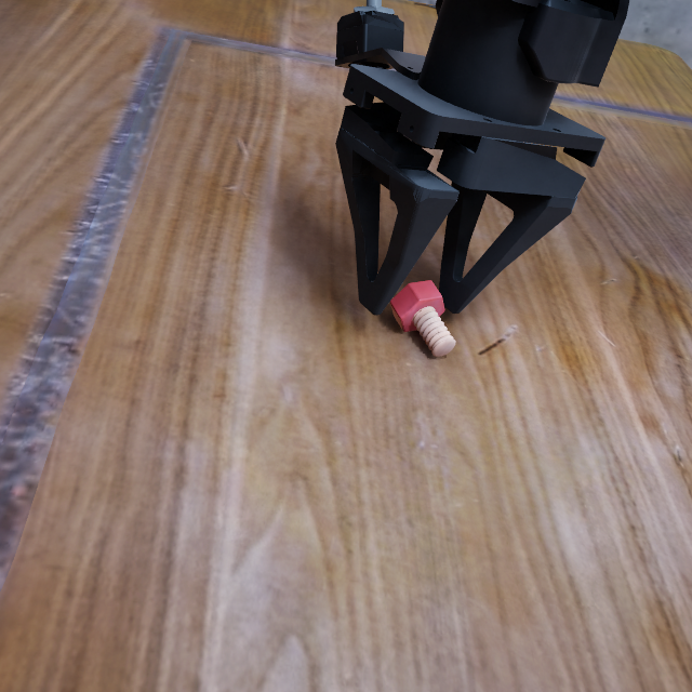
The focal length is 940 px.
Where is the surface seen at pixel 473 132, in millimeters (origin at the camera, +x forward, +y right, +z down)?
(369, 50, -83)

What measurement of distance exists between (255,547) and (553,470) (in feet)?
0.44

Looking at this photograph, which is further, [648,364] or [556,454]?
[648,364]

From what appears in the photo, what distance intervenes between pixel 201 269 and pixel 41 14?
0.38 metres

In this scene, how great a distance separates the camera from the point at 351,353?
0.43 metres

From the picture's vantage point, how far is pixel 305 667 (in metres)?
0.29

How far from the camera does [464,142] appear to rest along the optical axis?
0.38 meters

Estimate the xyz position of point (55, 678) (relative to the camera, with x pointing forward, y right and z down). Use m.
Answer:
(0.272, -0.083, 0.096)

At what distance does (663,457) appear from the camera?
407mm

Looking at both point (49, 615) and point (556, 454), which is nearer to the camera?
point (49, 615)

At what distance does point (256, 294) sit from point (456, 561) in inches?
6.99

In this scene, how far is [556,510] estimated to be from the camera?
368 mm

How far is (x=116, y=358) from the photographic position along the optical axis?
39.7 cm

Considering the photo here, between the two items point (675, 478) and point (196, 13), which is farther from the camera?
point (196, 13)

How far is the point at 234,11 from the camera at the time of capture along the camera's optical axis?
0.82 meters

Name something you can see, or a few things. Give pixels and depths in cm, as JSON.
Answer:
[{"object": "red screw", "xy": [422, 298], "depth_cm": 43.6}]

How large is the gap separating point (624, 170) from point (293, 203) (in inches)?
10.60

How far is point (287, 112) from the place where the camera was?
0.65 meters
